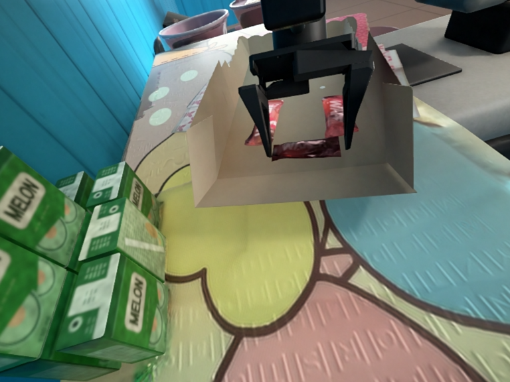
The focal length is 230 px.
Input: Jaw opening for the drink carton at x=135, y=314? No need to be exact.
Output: about 0.07 meters
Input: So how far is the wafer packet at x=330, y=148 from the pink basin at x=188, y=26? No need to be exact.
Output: about 0.91 meters
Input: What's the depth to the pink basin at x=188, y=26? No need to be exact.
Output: about 0.88 meters
